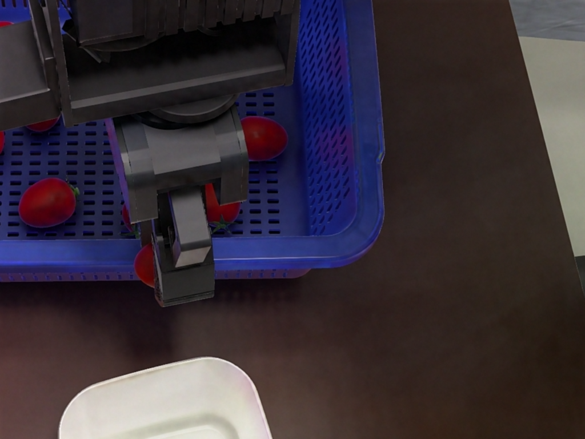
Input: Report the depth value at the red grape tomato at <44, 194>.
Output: roughly 869 millimetres
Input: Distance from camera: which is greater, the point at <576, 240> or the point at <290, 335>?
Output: the point at <576, 240>
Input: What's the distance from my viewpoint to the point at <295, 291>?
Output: roughly 894 millimetres
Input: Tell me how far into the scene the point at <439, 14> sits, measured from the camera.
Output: roughly 998 millimetres
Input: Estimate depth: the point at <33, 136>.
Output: roughly 918 millimetres
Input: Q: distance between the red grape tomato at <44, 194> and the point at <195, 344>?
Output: roughly 134 millimetres
